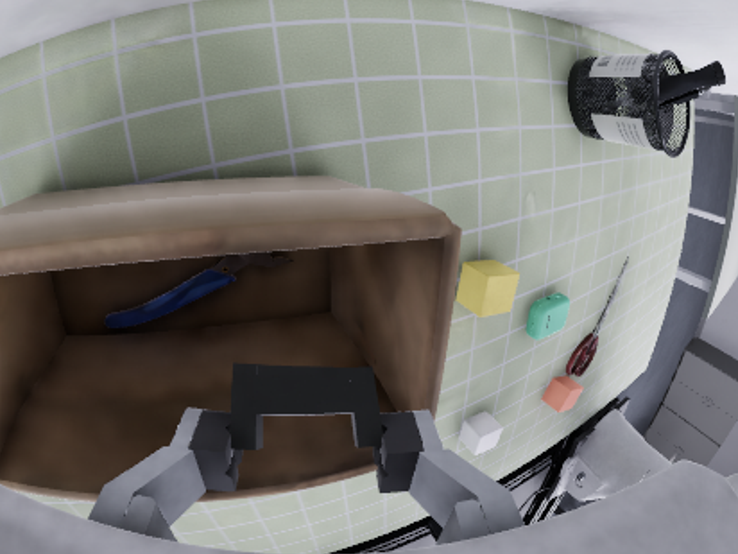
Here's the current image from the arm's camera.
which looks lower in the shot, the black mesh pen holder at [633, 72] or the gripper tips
The gripper tips
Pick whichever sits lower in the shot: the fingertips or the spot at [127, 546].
The spot at [127, 546]
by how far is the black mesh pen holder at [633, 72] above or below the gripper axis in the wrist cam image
Up 5.9 inches
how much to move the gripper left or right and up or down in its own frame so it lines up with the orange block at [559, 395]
Right 12.0 inches, down 8.2 inches
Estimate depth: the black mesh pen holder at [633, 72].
Around 7.5 inches
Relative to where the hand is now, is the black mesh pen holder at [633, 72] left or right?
Right
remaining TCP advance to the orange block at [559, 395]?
Around 8.4 inches
